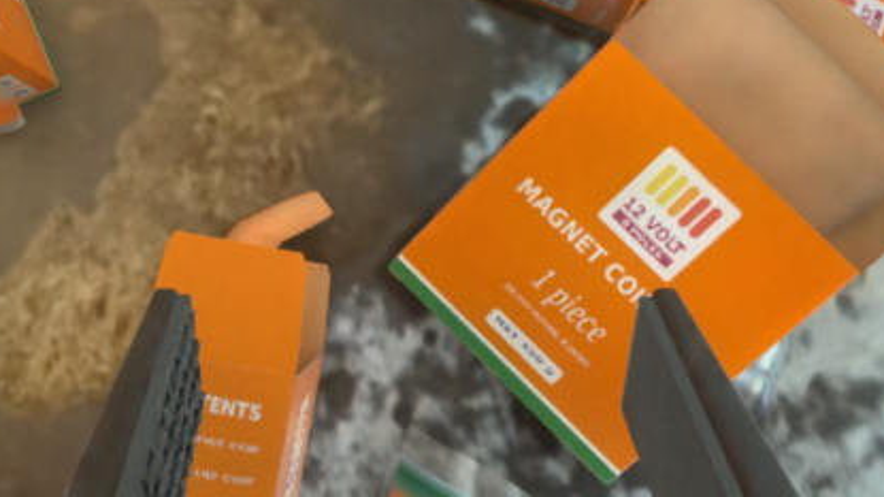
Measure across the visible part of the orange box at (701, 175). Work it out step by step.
True size ≈ 16.4 cm
Edge pixels: (498, 379), (860, 17)
Size in the image = √((860 - 498)² + (379 - 17)²) = 512 px
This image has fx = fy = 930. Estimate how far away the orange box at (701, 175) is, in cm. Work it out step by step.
Depth = focal length · true size / size in the image = 930 · 16.4 / 512 = 29.8 cm
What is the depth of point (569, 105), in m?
0.296
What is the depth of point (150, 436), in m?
0.126
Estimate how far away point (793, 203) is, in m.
0.328
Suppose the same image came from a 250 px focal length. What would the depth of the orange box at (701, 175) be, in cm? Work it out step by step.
Depth = focal length · true size / size in the image = 250 · 16.4 / 512 = 8.0 cm
